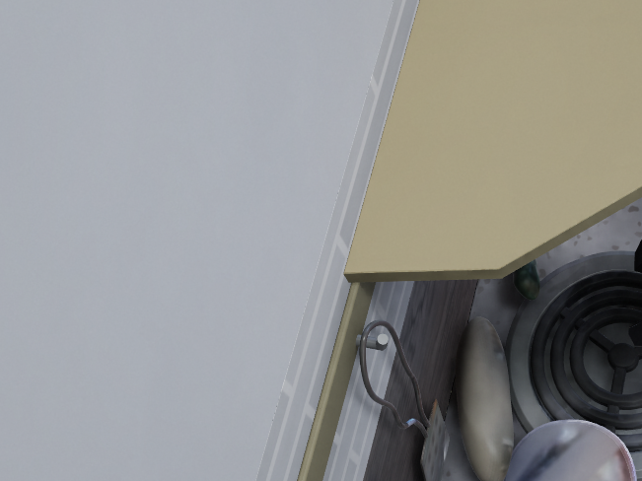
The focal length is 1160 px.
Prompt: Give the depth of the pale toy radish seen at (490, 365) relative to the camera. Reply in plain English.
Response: Looking through the camera, the pale toy radish seen at (490, 365) is about 62.8cm away.

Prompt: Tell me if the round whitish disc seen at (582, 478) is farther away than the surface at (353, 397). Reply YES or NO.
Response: YES

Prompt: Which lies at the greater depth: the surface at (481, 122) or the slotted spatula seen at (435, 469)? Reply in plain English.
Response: Comparing the slotted spatula seen at (435, 469) and the surface at (481, 122), the more distant object is the slotted spatula seen at (435, 469).

